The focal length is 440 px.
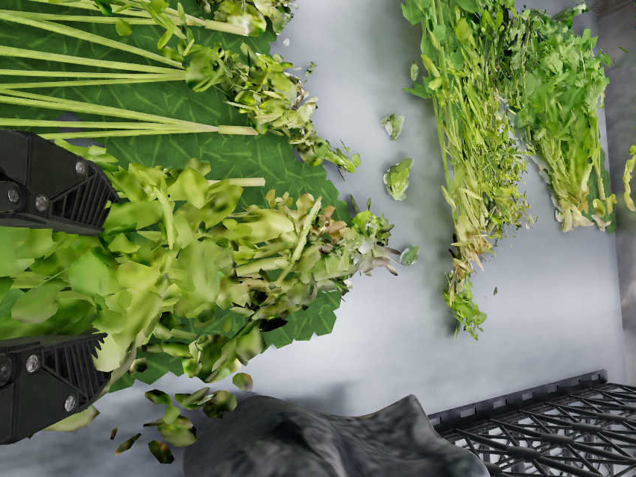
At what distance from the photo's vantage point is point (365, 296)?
31.6cm

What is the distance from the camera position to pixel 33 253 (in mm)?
144

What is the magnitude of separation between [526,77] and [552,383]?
29.6 cm

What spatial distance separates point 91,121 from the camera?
0.222 m

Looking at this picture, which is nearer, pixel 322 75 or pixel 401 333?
pixel 322 75

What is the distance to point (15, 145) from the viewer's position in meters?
0.117

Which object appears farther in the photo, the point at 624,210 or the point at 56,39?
the point at 624,210

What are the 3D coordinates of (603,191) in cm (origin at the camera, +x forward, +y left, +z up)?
(51.9, -33.3, 5.5)

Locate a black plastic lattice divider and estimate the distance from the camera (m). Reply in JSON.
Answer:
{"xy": [447, 430], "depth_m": 0.348}

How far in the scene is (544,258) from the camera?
1.487ft

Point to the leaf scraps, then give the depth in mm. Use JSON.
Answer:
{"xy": [392, 121], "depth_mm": 341}

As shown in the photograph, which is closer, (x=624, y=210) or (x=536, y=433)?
(x=536, y=433)

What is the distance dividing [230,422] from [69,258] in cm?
11.2

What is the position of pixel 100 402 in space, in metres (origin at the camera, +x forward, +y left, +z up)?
(0.214, 0.108, -0.081)

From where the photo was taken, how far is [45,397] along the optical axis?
0.126 metres

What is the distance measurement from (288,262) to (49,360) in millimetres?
108

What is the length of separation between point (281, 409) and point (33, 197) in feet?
0.498

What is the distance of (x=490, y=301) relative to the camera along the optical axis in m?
0.397

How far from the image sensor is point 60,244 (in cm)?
15.3
